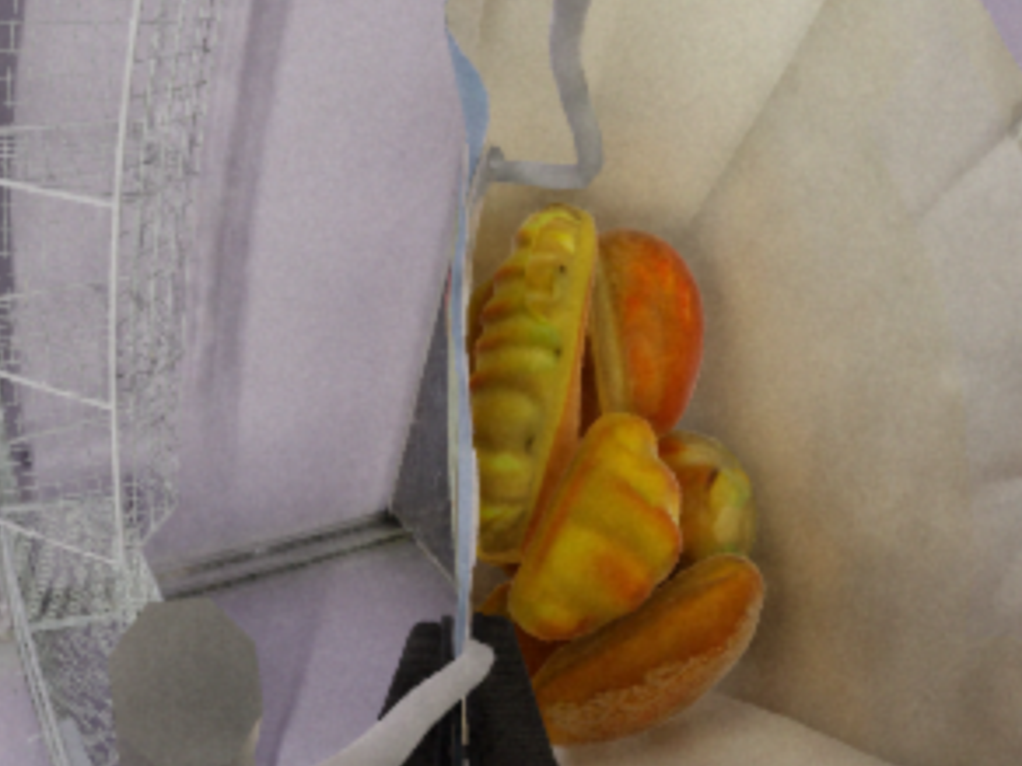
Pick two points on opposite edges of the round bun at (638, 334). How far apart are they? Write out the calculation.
Physical size ≈ 4.8 cm
Endpoints: (588, 334), (703, 334)
Size in pixels = 703 - 588 = 115 px
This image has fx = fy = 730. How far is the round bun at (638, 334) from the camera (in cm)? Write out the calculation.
Depth = focal length * physical size / size in pixels = 730 * 4.8 / 115 = 30.5 cm
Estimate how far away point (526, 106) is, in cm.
23.0
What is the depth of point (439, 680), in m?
0.07
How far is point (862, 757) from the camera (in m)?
0.16
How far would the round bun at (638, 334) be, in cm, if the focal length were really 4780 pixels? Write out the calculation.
Depth = focal length * physical size / size in pixels = 4780 * 4.8 / 115 = 199.5 cm
